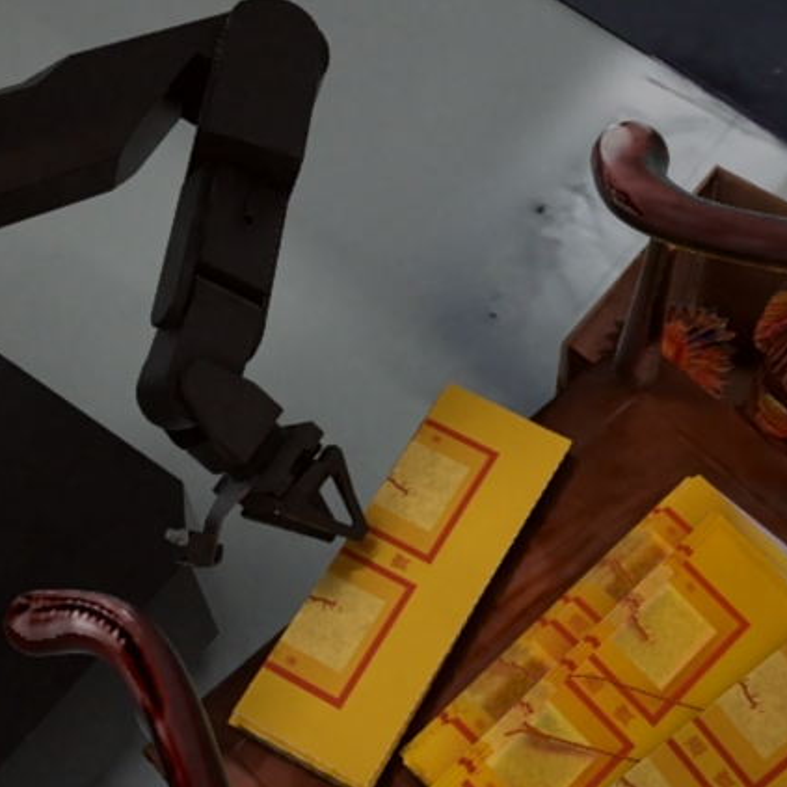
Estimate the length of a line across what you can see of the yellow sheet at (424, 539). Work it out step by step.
Physical size ≈ 33.4 cm
Opposite edges: (299, 749), (503, 407)
Size in the image = √((503 - 299)² + (749 - 407)²) = 398 px
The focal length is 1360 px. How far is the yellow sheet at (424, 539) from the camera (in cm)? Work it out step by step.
Depth = focal length × physical size / size in the image = 1360 × 33.4 / 398 = 114.1 cm
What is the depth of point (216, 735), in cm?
105.1
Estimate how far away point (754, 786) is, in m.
1.02
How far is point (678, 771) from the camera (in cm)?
101.9
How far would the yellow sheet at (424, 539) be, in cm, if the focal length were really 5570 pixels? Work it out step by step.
Depth = focal length × physical size / size in the image = 5570 × 33.4 / 398 = 467.4 cm
